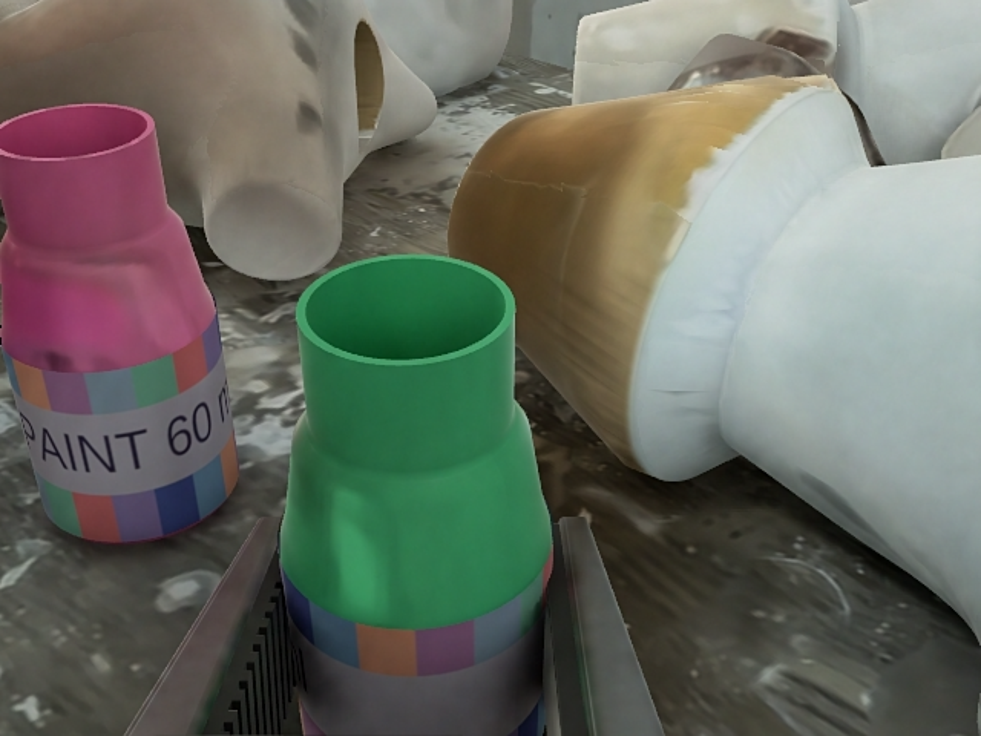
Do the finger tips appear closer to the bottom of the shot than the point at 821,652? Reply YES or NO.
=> NO
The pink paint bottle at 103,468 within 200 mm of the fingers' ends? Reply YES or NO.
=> YES
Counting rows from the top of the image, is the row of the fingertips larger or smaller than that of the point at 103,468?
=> larger
